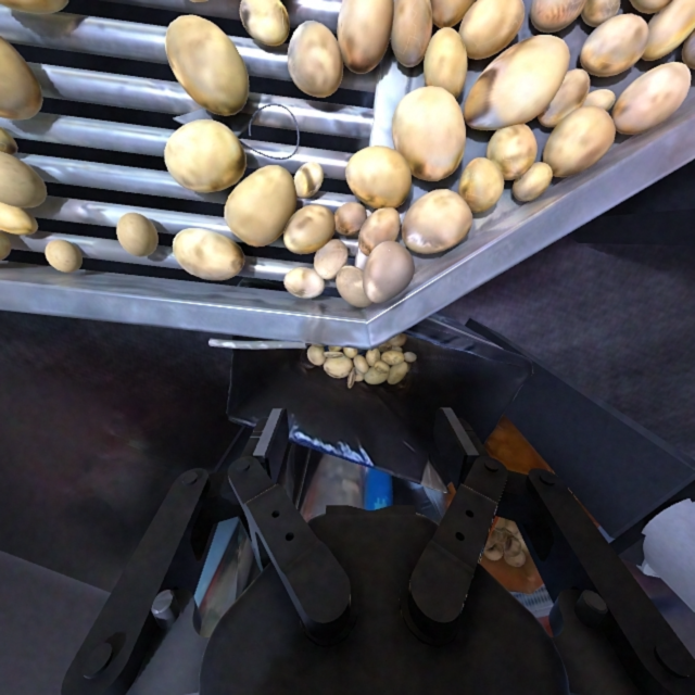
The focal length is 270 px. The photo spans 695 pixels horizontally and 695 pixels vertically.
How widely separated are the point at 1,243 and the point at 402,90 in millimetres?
360

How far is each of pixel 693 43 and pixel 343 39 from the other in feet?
0.770

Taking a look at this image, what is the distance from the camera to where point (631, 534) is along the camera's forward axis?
378 millimetres

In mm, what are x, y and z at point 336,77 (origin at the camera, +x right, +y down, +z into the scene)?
(-8, -186, 186)

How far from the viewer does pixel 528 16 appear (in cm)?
19.0

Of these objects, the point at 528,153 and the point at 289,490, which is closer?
the point at 528,153

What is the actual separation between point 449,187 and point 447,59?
0.077 meters

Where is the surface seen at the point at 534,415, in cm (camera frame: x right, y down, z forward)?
(40.5, 14.7, 58.4)

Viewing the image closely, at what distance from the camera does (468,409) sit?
0.430 meters

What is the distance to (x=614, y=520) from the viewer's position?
39.3cm

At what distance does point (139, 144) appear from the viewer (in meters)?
0.224

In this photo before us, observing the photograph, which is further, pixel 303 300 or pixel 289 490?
pixel 289 490

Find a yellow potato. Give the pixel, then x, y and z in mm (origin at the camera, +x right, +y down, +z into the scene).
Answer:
[211,156], at (-97, -136, 193)

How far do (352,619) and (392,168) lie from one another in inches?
9.36

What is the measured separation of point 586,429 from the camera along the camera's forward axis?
478 millimetres

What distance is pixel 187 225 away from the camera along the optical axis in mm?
245

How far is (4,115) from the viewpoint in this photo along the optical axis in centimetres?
19.9
